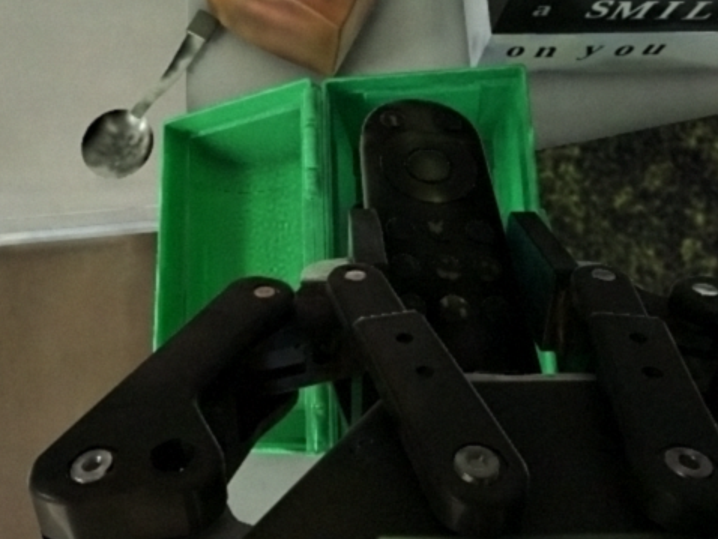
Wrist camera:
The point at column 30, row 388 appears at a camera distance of 83.9 centimeters.
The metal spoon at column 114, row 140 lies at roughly 28.0 centimeters from the camera.
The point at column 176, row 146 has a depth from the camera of 26.7 centimeters.
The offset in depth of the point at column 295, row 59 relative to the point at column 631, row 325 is 19.5 centimeters.
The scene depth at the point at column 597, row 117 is 30.5 centimeters.
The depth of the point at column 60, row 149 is 60.5 centimeters.
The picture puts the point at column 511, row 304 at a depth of 15.5 centimeters.
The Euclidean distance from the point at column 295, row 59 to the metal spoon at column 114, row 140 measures 9.5 centimeters.
